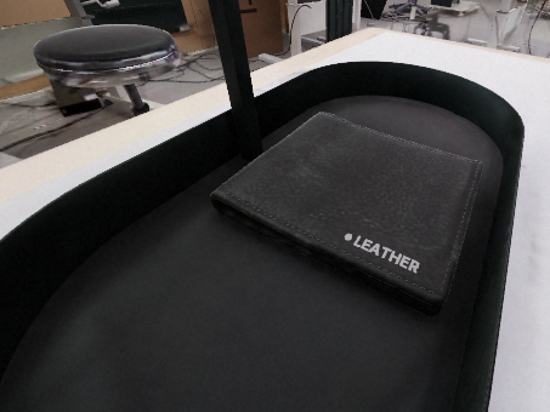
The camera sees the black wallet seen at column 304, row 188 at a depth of one hundred forty-one millimetres.
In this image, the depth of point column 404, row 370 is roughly ninety millimetres.
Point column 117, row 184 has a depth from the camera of one hundred forty-four millimetres.
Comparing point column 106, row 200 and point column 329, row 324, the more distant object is point column 106, row 200.
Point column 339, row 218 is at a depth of one hundred twenty-five millimetres.
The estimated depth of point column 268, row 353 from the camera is one hundred four millimetres.
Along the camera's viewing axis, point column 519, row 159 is one hundred sixteen millimetres out.
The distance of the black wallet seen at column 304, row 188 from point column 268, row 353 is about seventy-one millimetres.
